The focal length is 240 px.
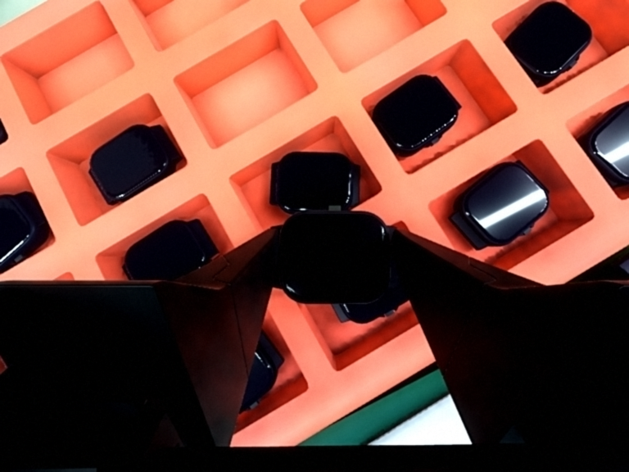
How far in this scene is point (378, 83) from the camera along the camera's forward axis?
15.4 centimetres

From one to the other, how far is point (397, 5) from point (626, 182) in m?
0.198

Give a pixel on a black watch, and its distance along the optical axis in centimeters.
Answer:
(388,280), 10.9 centimeters

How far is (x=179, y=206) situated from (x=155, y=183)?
32mm

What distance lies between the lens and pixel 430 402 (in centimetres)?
15.8

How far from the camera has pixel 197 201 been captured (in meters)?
0.160

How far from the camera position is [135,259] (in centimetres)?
15.8

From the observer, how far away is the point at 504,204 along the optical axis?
152 millimetres

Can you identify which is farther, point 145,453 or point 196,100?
point 196,100

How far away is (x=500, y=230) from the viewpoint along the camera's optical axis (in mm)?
151

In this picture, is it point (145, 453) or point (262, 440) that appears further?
point (262, 440)

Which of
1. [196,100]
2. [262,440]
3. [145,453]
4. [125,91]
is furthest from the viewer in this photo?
[196,100]

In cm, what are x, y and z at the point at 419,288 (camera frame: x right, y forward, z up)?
(3.8, 8.6, -1.9)

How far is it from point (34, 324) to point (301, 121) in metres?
0.150

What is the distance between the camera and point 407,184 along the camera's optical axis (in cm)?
14.8

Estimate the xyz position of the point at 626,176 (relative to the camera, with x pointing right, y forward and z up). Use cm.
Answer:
(19.7, 15.1, 3.8)

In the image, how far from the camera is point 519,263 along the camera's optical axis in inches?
5.61

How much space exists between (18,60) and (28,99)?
32mm
